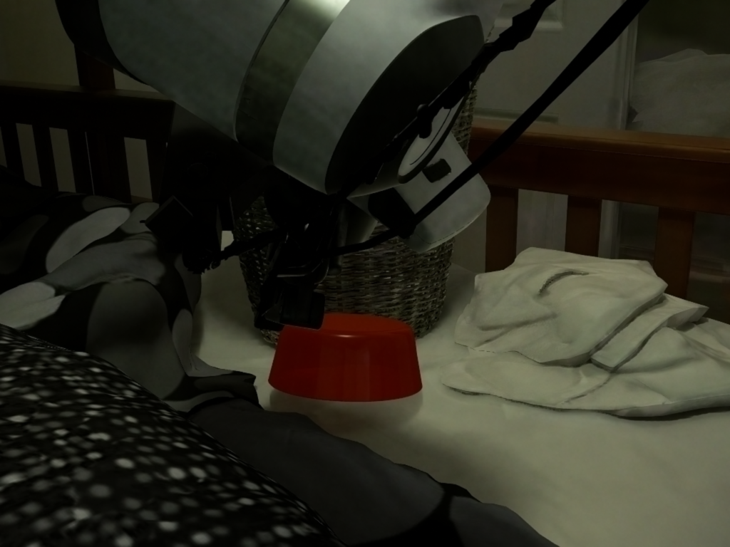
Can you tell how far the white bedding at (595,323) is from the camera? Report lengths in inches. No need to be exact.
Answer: 27 inches
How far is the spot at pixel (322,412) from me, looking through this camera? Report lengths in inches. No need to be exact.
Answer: 26 inches
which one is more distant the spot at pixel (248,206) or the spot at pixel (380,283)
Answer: The spot at pixel (380,283)
